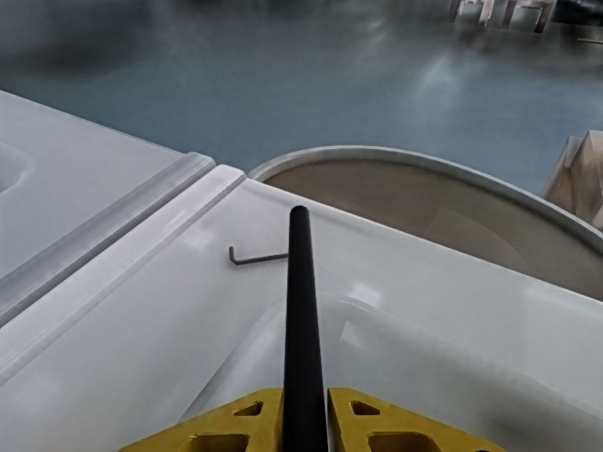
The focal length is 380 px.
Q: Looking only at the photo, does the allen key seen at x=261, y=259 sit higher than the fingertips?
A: yes
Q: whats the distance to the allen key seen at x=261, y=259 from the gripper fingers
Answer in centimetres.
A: 12.3
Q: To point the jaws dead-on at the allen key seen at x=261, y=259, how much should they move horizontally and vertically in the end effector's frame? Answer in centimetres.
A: 2.1 left; 2.1 down
